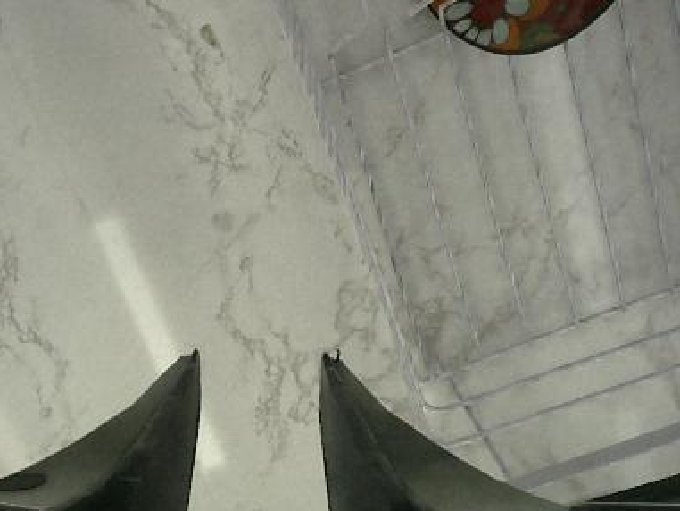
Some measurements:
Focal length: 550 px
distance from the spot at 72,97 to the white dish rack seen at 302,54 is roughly 0.155 m
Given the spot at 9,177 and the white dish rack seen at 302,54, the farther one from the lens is the spot at 9,177.
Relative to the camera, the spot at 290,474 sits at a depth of 0.389 m.
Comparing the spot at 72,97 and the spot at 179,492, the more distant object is the spot at 72,97.
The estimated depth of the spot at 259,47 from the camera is 0.325 m.
